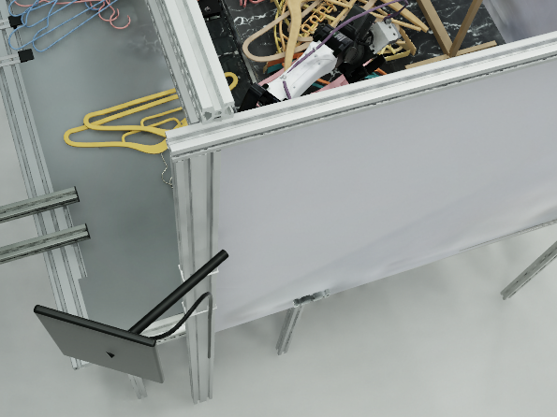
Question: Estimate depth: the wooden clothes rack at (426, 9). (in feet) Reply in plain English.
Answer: It's 7.4ft away.

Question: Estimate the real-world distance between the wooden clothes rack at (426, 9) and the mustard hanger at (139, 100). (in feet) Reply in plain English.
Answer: Approximately 2.7ft.

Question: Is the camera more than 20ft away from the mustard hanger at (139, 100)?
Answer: nope

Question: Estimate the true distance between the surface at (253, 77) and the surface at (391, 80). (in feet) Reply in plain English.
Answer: Best guess: 3.8ft.

